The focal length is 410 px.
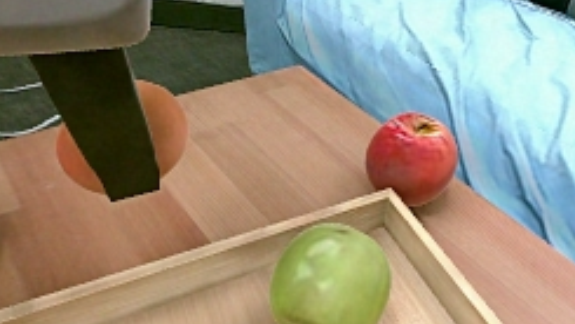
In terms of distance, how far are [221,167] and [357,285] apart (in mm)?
217

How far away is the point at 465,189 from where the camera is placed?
357 millimetres

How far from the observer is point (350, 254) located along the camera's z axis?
21.7cm

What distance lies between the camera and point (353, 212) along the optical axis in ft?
0.984

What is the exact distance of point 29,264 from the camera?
1.077ft

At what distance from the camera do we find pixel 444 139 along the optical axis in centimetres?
30.5

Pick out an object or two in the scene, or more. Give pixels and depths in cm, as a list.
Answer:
- red apple (423, 163): 29.7 cm

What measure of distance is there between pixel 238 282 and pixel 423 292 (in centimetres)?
12.9

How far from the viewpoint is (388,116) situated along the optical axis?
0.746 meters

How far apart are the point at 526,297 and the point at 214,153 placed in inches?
11.82

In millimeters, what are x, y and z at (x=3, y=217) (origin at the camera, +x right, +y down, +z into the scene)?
(-191, 44, 365)

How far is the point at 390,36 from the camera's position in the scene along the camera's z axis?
709mm

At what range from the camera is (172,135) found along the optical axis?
19.6cm

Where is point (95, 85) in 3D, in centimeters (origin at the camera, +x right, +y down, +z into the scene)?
(-5.2, -2.1, 14.4)
